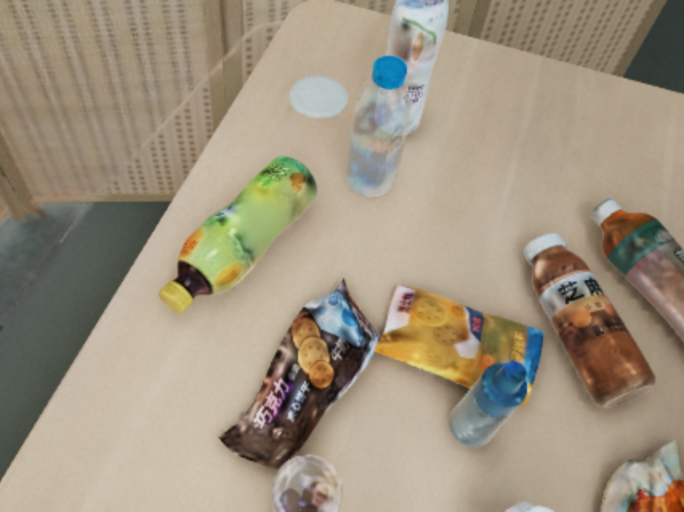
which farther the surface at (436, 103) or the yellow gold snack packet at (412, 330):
surface at (436, 103)
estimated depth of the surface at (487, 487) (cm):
61
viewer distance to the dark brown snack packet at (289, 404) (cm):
61
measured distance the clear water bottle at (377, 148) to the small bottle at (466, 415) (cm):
28
